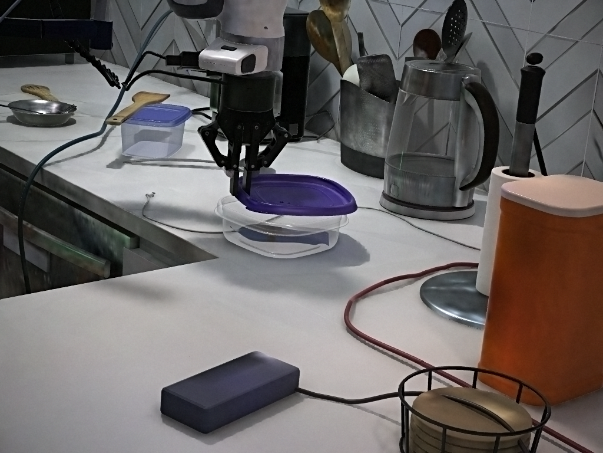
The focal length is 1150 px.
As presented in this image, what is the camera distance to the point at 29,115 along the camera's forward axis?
222.5 cm

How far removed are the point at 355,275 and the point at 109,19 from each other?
1.600m

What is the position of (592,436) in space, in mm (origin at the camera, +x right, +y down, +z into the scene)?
(293, 211, 1161)

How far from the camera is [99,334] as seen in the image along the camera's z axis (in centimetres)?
130.5

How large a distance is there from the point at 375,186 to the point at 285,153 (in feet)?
0.815

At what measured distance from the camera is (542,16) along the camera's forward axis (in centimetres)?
189.7

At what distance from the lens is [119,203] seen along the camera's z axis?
5.897 ft

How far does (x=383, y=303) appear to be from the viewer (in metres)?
1.472

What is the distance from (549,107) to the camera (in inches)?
75.21

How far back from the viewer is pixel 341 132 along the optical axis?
2.139 m

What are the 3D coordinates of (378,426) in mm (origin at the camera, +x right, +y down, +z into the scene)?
(77, 198, 1144)

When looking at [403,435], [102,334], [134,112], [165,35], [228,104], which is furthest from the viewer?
[165,35]

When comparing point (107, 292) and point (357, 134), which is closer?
point (107, 292)

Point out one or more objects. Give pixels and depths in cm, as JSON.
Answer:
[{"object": "slotted spoon", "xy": [460, 6], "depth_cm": 189.4}, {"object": "wire coaster holder", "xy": [440, 419], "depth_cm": 107.1}, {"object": "wooden spatula", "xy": [145, 99], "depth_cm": 216.7}, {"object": "glass electric kettle", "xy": [445, 122], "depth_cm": 180.7}, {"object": "purple lid", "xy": [284, 186], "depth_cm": 170.4}]

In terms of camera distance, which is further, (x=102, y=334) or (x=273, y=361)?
(x=102, y=334)

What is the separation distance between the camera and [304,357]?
4.234ft

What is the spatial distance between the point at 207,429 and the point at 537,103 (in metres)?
0.608

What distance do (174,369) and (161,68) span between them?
5.442 feet
